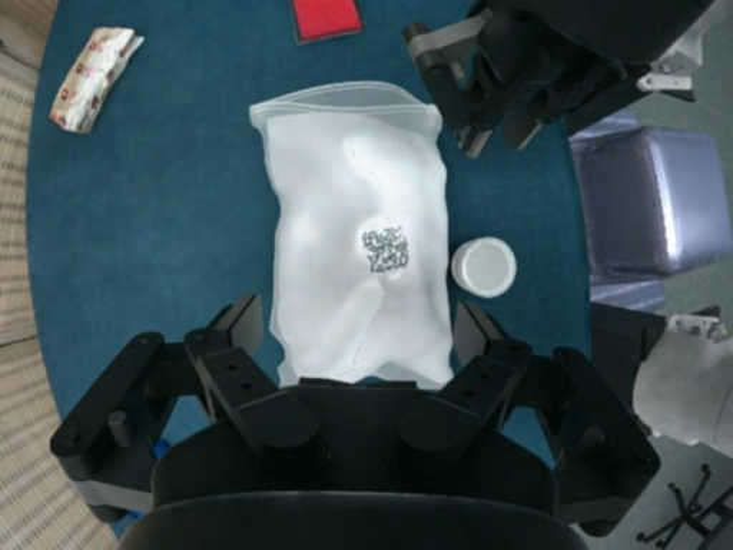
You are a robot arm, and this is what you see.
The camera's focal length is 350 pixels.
whether the white zip bag at pixel (321,185) is farther from the viewer than the spot at (337,49)
Yes or no?
no

The white zip bag at pixel (321,185) to the spot at (214,235), how far? [mm]
142 mm

Judging from the image, how far is the spot at (503,161) from the spot at (640,169)? [mm]
220 mm

I need to know which of the spot at (503,161) and the spot at (609,103) is farther from the camera.
the spot at (609,103)

Please tell me the depth of the spot at (640,169) as seen from the camera. [mm]
343 mm

